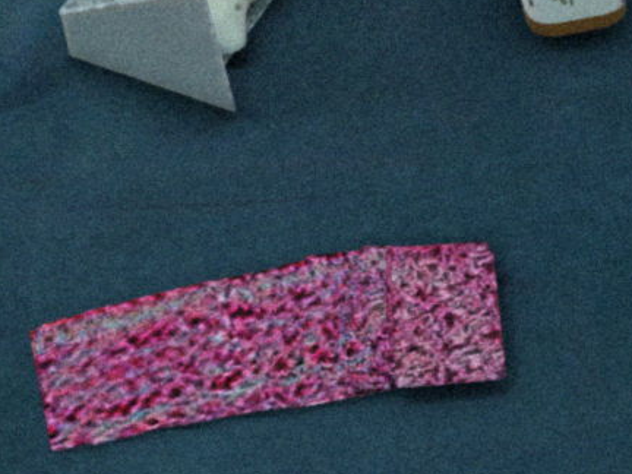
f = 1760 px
Let me check the distance from the pink patterned strip at (286,343) to the pink speckled strip at (205,347). Answer: 4.5cm
Estimate the camera's range to the pink patterned strip at (286,343). Answer: 95.7cm
What's the z-distance of the pink speckled strip at (205,347) from the camera? Answer: 96.3cm
Estimate how far from the lens the spot at pixel (189,236) is. Answer: 102.0cm
